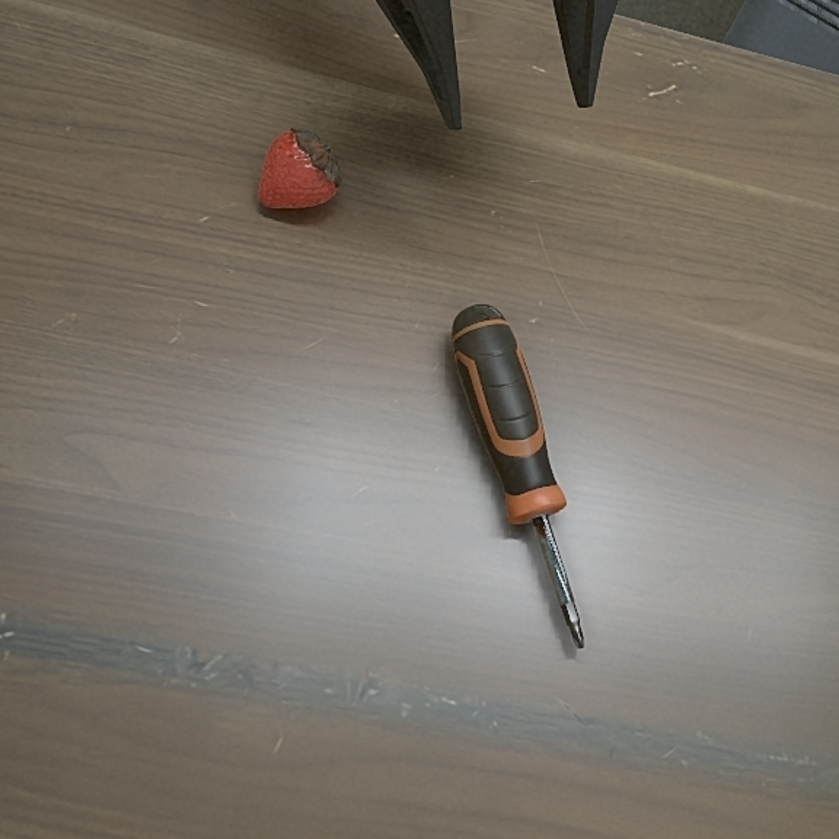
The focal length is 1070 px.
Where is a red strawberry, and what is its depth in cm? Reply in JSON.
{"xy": [292, 165], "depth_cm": 58.5}
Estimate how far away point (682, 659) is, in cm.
57.3
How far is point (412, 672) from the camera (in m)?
0.543
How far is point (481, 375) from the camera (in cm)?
57.0
